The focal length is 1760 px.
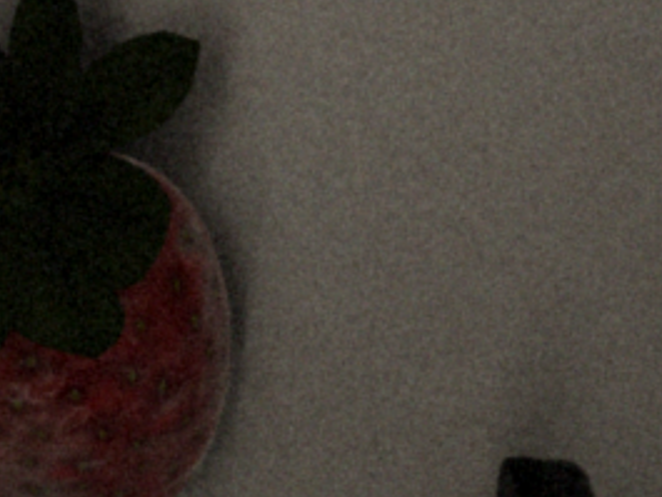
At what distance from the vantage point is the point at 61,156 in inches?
7.10

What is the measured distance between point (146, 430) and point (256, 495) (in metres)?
0.037

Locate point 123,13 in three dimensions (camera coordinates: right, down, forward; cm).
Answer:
(-2.4, -2.7, 20.6)

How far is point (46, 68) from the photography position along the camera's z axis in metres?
0.183

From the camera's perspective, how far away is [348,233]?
218 mm

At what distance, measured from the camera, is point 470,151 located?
21.5cm

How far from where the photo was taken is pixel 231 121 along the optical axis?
8.35 inches

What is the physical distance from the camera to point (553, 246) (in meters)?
0.220

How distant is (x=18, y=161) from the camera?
180 millimetres

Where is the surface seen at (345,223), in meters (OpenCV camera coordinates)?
(0.002, -0.003, 0.218)

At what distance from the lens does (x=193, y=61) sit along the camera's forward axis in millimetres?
185

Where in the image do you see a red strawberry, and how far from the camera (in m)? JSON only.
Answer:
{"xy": [48, 400], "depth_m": 0.190}
